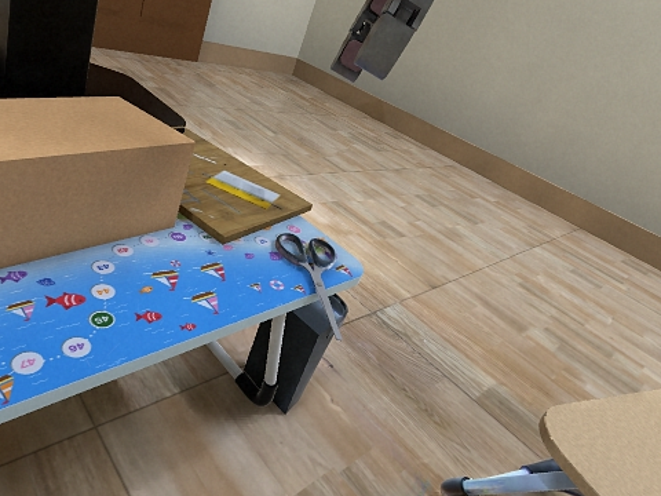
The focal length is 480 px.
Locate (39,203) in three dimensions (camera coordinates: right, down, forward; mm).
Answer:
(-246, -37, 374)

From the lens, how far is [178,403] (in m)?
0.696

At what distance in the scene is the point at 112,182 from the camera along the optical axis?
1.389 feet

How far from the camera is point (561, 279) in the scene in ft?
5.418

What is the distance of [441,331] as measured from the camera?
44.14 inches

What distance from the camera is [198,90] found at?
6.896 feet

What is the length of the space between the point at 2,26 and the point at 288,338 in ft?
2.323

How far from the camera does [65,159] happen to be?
37.0 cm

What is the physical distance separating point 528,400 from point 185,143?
2.841 feet

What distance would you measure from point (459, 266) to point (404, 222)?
0.775 ft

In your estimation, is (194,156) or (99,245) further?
(194,156)

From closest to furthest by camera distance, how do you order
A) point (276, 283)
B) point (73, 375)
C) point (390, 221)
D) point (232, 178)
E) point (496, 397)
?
point (73, 375) < point (276, 283) < point (232, 178) < point (496, 397) < point (390, 221)

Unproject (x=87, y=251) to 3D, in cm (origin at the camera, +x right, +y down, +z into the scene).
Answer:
(-23.7, 0.3, 44.1)

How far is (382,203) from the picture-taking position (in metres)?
1.673

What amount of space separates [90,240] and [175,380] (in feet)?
1.149

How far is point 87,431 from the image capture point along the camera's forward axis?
60.6 centimetres

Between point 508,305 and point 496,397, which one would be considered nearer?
point 496,397
